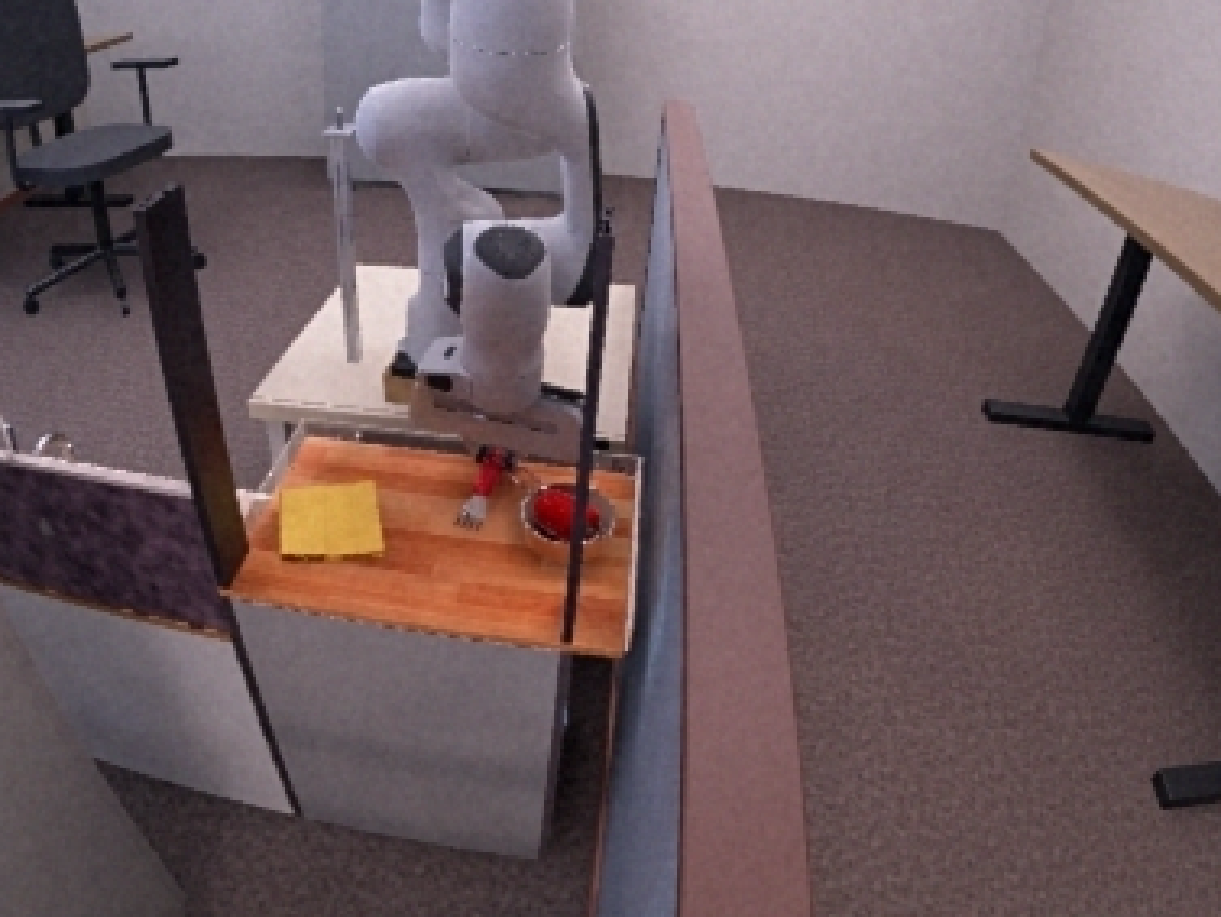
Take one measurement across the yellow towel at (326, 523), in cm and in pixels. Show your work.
Real size ≈ 10.9 cm
Endpoints: (278, 529), (378, 518)
Size in the image = sqrt((378 - 278)^2 + (529 - 518)^2) = 101 px
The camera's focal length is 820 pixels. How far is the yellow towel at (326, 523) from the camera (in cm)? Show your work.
Distance from the camera = focal length * real size / size in the image = 820 * 10.9 / 101 = 88.5 cm
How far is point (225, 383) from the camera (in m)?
1.978
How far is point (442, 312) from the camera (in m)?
1.042
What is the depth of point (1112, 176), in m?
1.588
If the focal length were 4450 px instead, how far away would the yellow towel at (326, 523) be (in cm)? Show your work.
Distance from the camera = focal length * real size / size in the image = 4450 * 10.9 / 101 = 480.2 cm
